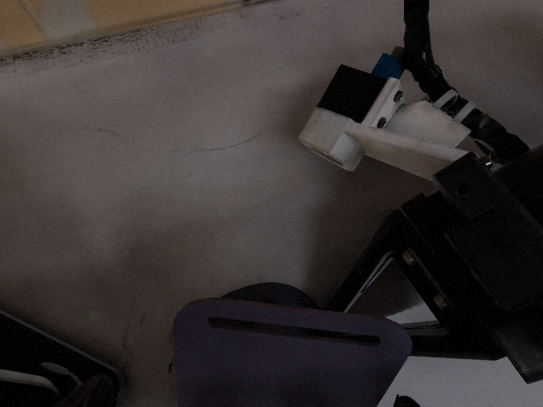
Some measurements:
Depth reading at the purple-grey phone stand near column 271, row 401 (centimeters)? 8.6 cm
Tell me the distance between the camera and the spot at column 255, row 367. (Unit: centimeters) 7.7 cm
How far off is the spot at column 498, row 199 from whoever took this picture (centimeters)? 9.2 cm
